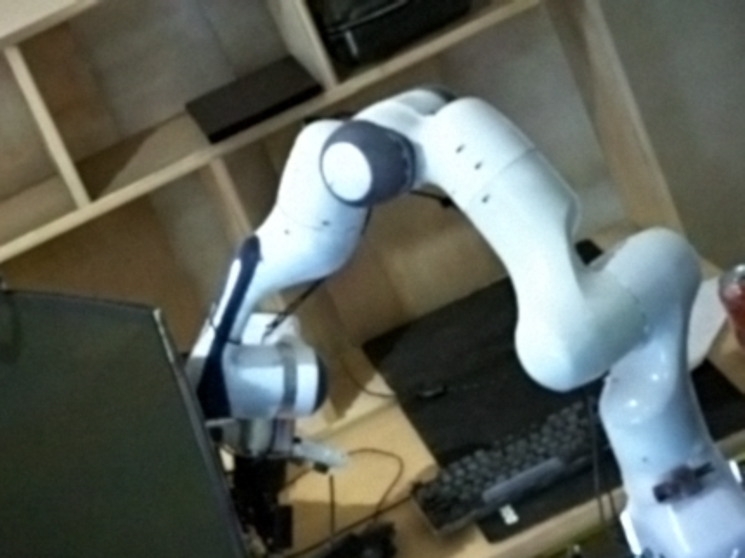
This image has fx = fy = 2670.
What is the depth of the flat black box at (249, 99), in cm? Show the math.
Physical size ≈ 18.2 cm
Opposite edges: (197, 124), (309, 72)
Apparent size = √((309 − 197)² + (124 − 72)²) = 123 px
Depth = focal length × physical size / apparent size = 2670 × 18.2 / 123 = 395.1 cm
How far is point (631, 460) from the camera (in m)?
3.10
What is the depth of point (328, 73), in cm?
382.6
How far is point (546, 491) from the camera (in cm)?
357.3
